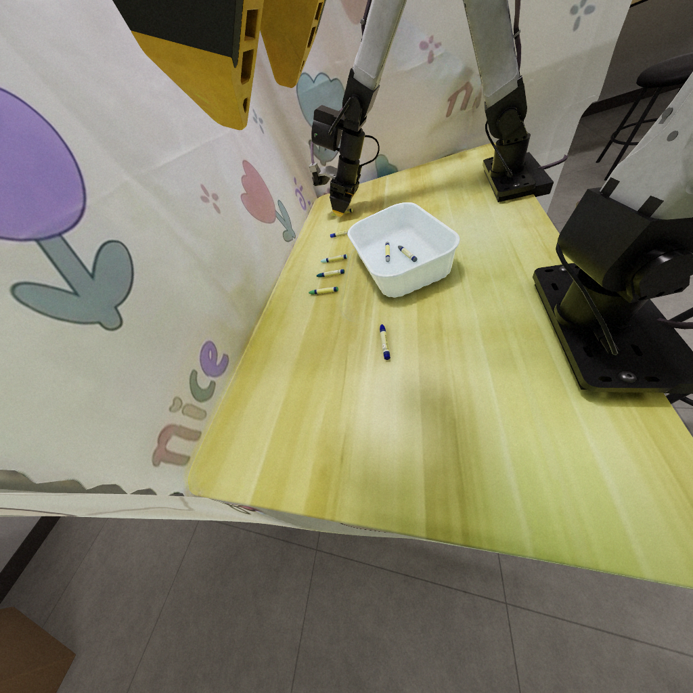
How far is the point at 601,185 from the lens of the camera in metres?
1.518

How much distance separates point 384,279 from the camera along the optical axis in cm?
40.5

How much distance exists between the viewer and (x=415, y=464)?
0.890 ft

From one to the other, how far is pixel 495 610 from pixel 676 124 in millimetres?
1041

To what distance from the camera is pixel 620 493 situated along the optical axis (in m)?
0.208

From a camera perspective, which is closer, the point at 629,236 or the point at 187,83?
the point at 187,83

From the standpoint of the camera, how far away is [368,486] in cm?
27.3

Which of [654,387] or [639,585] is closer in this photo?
[654,387]

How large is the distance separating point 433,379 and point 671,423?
0.723 ft

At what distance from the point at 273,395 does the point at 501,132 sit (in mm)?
679

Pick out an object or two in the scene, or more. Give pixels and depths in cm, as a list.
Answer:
- white plastic storage box (403,224): 55.8 cm

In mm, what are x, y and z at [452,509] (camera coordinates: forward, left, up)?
(238, -109, -168)

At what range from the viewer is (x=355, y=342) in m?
0.410

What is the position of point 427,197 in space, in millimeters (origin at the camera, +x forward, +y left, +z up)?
(634, -223, 411)

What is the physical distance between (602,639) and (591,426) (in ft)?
2.687

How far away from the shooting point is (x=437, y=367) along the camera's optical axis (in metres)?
0.333

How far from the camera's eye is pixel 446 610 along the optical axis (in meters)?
0.676

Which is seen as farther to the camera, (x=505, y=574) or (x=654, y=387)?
(x=505, y=574)
